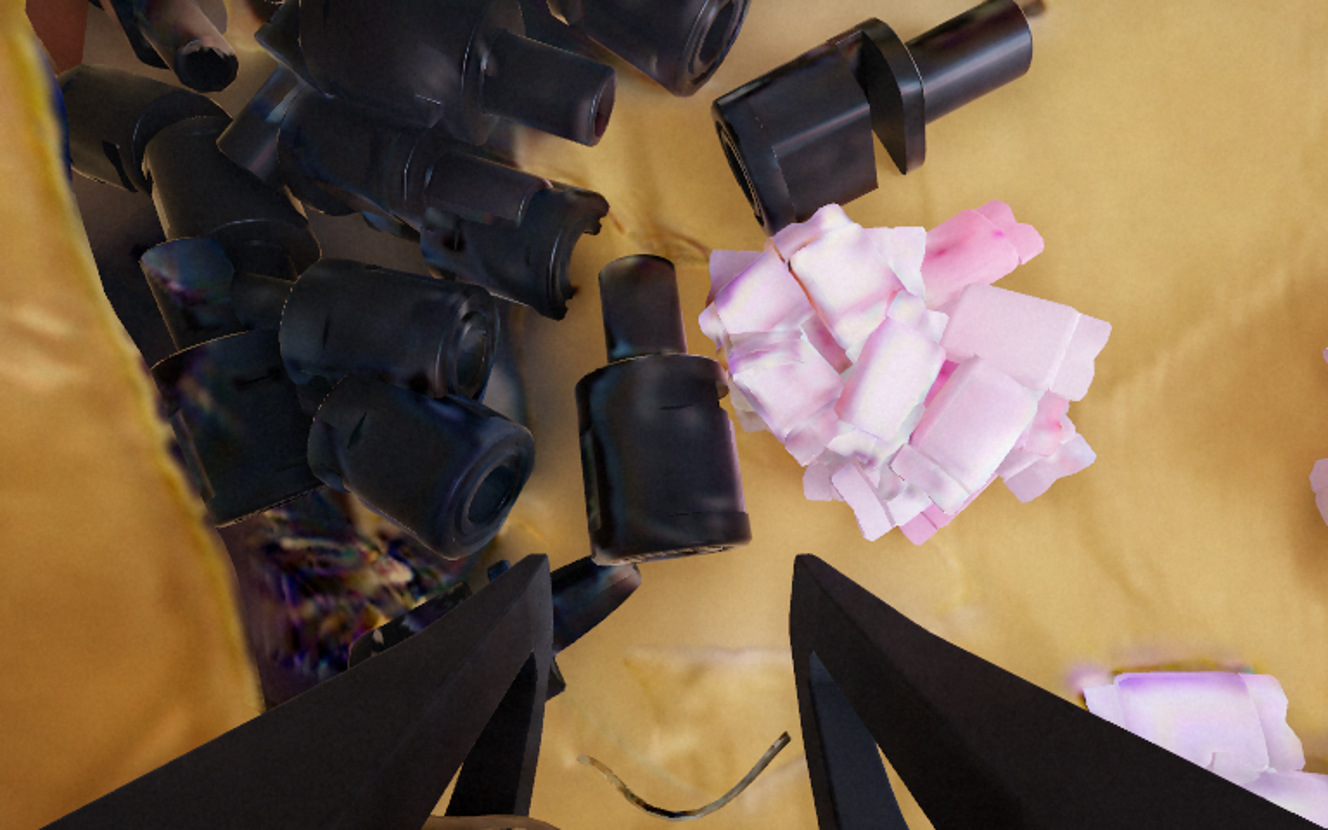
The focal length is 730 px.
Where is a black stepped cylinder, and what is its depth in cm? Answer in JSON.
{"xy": [678, 429], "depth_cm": 11.6}
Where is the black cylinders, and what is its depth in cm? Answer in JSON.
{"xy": [329, 414], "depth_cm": 12.7}
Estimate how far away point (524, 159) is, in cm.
15.9
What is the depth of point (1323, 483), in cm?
11.0
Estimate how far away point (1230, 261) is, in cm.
12.1
